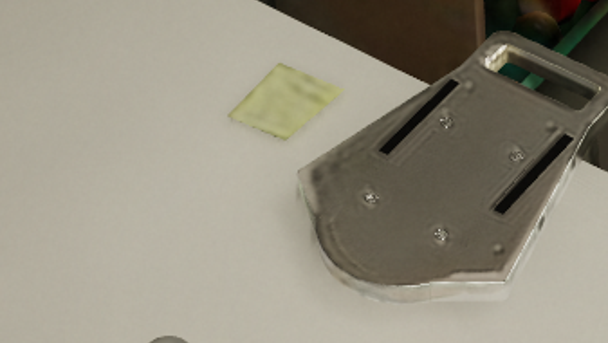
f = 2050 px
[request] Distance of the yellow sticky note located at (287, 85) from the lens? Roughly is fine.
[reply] 1.7 m.
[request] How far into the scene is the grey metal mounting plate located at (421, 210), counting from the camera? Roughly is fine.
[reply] 1.6 m.
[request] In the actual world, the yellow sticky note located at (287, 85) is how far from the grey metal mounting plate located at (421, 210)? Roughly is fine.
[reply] 0.2 m.
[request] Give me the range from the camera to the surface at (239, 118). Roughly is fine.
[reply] 1.7 m.
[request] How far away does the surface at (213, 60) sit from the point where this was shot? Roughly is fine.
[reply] 1.7 m.
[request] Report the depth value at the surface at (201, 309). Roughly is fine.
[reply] 1.5 m.
